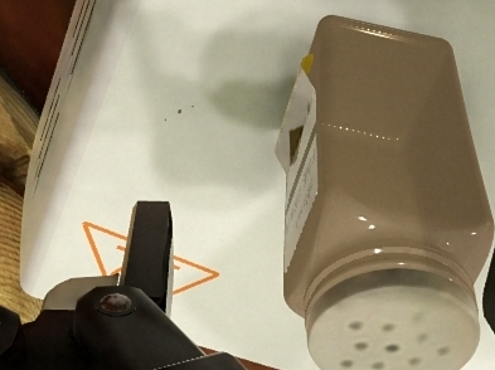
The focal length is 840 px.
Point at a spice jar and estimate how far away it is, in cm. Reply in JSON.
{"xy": [389, 190], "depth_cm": 19.5}
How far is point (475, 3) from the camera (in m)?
0.241
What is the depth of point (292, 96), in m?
0.238
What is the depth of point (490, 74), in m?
0.258
